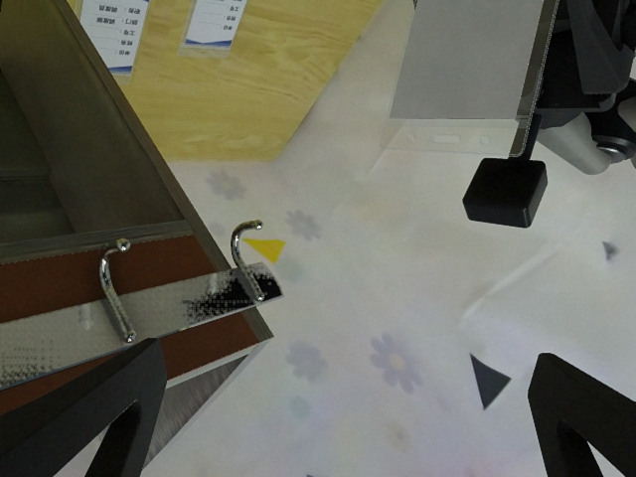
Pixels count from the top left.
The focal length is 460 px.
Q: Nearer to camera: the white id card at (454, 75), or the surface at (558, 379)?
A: The surface at (558, 379) sits closer.
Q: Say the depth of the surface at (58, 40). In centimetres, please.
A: Close to 36.2 cm.
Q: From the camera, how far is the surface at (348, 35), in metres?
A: Estimated at 0.742 m.
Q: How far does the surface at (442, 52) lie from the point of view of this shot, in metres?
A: It's about 0.238 m away.
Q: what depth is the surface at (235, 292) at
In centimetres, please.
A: The camera is 26.6 cm from the surface at (235, 292).
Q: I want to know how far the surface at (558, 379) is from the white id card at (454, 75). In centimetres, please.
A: They're about 17.5 cm apart.
